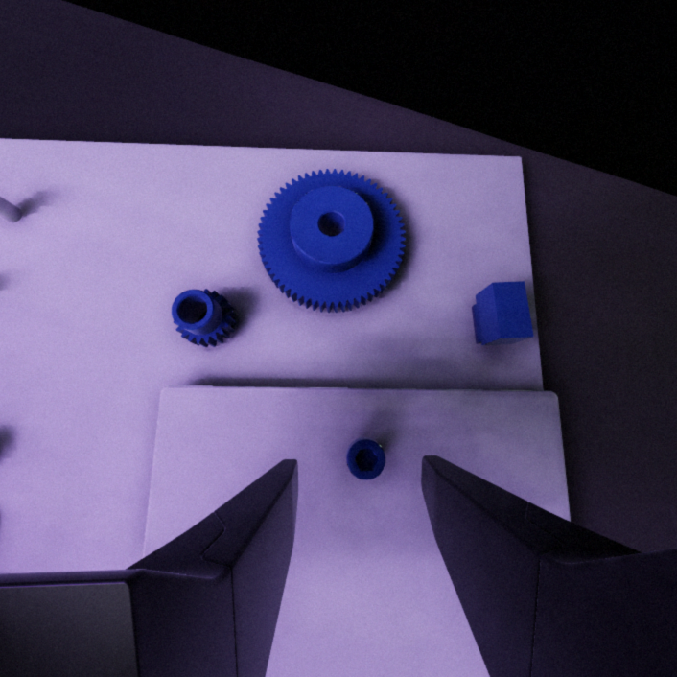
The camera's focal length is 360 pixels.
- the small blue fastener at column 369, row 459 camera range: 12.2cm
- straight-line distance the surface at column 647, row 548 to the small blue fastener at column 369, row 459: 12.6cm
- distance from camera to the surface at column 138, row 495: 14.1cm
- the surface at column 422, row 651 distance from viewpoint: 12.2cm
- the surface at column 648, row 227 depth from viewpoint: 17.2cm
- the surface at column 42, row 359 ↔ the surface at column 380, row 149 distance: 17.6cm
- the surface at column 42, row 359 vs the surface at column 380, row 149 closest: the surface at column 42, row 359
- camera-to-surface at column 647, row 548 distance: 14.7cm
